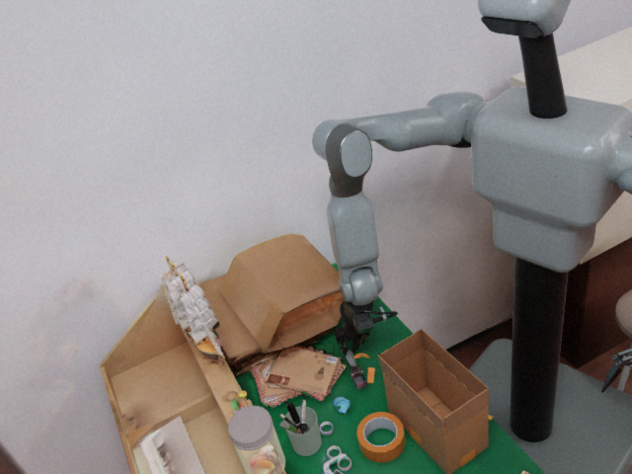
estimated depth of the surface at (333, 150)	128 cm.
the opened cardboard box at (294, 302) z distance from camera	161 cm.
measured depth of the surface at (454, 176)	215 cm.
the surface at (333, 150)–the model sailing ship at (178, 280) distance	48 cm.
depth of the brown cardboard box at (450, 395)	150 cm.
